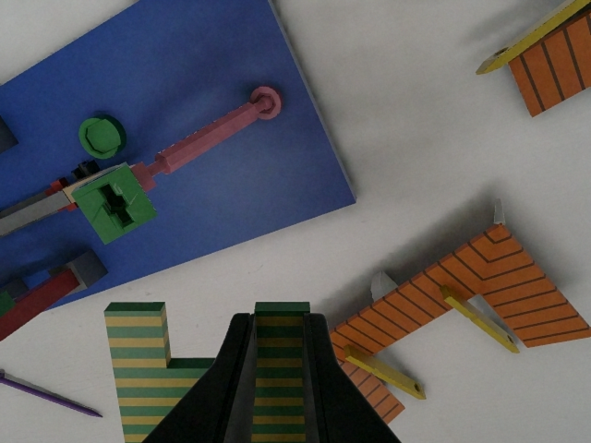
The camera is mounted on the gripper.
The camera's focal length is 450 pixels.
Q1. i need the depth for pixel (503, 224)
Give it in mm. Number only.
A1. 286

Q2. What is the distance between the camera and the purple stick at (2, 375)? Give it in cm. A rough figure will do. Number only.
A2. 50

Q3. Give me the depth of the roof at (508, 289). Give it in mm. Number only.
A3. 311

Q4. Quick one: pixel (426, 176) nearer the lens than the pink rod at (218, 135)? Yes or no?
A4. No

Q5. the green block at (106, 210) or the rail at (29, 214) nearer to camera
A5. green block

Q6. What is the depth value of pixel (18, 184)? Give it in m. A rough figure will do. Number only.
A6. 0.37

